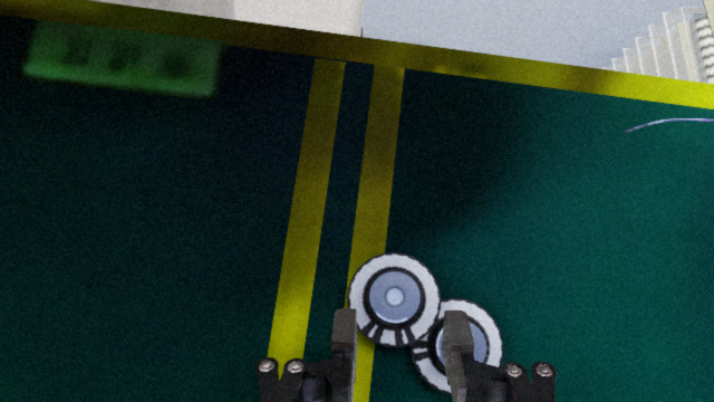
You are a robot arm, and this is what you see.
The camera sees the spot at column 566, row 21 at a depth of 1.124m.
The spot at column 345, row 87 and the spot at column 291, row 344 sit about 0.124m from each other.
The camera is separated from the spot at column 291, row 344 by 0.208m.
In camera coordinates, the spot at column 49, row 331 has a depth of 0.204m.
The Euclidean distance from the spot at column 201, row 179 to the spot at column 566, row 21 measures 1.137m.
